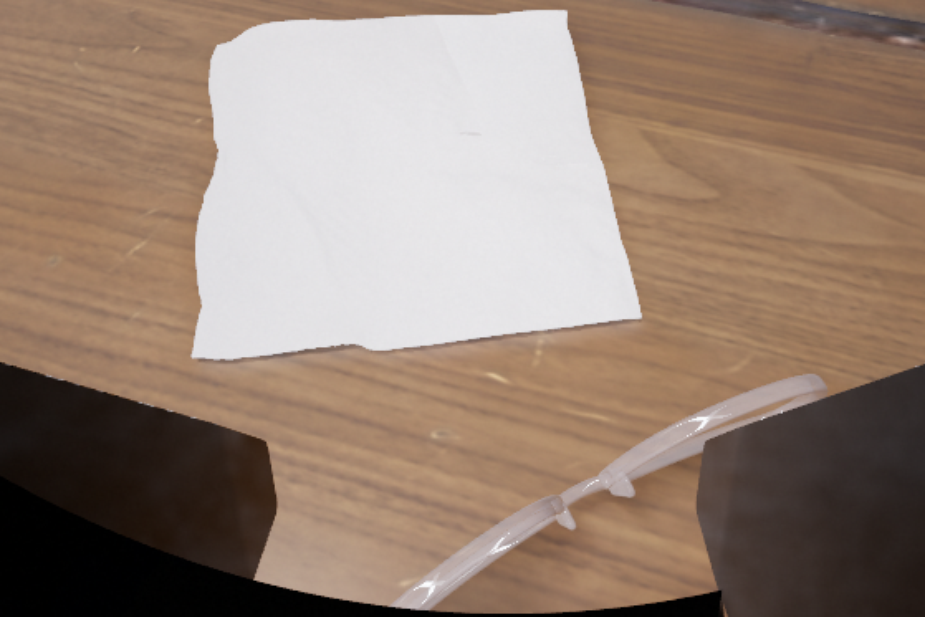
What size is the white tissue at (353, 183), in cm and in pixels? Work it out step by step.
Actual size ≈ 13.9 cm
Endpoints: (205, 192), (605, 170)
Size in pixels = √((605 - 205)² + (192 - 170)²) = 401 px
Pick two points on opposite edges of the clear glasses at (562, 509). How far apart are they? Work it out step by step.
Actual size ≈ 10.8 cm
Endpoints: (395, 600), (815, 374)
Size in pixels = √((815 - 395)² + (600 - 374)²) = 477 px
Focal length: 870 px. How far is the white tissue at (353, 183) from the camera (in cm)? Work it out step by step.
Depth = focal length × actual size / size in pixels = 870 × 13.9 / 401 = 30.2 cm
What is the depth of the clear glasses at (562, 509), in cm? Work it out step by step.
Depth = focal length × actual size / size in pixels = 870 × 10.8 / 477 = 19.7 cm
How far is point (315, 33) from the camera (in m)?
0.346
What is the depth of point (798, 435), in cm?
7.9
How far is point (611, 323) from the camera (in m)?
0.270
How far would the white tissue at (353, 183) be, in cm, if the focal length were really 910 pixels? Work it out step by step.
Depth = focal length × actual size / size in pixels = 910 × 13.9 / 401 = 31.5 cm
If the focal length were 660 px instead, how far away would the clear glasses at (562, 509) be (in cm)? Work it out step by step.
Depth = focal length × actual size / size in pixels = 660 × 10.8 / 477 = 14.9 cm
